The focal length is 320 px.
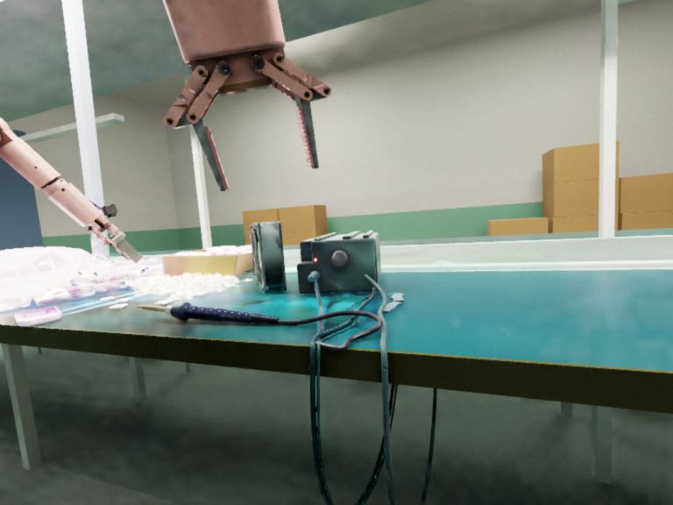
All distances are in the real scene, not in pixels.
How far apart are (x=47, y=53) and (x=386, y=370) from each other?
1.664 meters

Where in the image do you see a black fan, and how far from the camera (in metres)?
(261, 245), 0.538 metres

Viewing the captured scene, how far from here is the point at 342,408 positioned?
148.2 cm

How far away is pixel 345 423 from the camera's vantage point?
1.372 m

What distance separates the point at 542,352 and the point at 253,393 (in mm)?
1661

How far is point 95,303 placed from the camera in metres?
0.566

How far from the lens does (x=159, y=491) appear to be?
1079 mm

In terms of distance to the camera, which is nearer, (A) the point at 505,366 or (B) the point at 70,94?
(A) the point at 505,366

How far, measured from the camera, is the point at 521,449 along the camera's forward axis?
1153mm

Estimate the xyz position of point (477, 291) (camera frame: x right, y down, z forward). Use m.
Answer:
(0.201, 0.056, 0.464)

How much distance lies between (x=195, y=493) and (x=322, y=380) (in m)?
0.791

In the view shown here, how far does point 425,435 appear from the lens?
1.261 metres

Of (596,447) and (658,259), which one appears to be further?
(596,447)

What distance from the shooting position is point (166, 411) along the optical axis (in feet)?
5.103

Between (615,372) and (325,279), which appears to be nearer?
(615,372)

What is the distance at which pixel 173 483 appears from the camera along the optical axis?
1109 mm

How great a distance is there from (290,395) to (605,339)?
1560 mm

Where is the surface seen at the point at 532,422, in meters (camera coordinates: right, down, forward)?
(0.782, 0.677, 1.294)

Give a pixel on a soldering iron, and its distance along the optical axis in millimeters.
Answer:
(177,312), 407 millimeters
